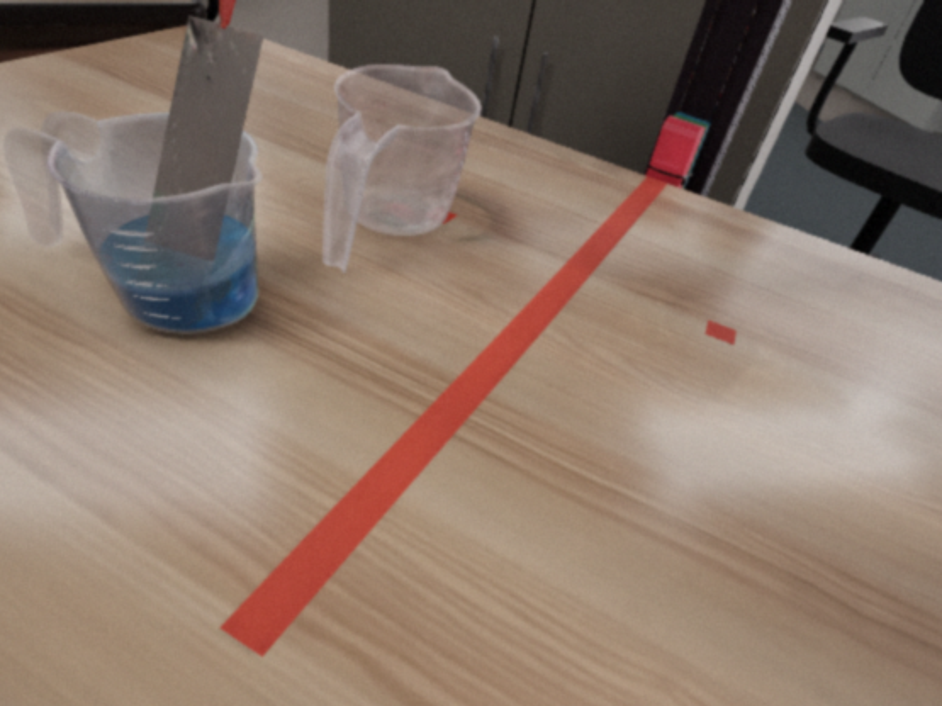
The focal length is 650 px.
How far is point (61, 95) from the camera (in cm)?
54.6
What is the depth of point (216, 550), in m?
0.264
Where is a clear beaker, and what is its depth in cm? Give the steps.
Pixel: (173, 287)
Edges: (133, 115), (133, 318)
Size in the image = 318 - 115 = 203 px
True size: about 10.5 cm
Distance = focal length * true size / size in the image = 650 * 10.5 / 203 = 33.6 cm
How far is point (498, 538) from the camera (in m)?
0.289
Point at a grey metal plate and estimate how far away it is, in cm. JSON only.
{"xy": [207, 44], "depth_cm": 33.2}
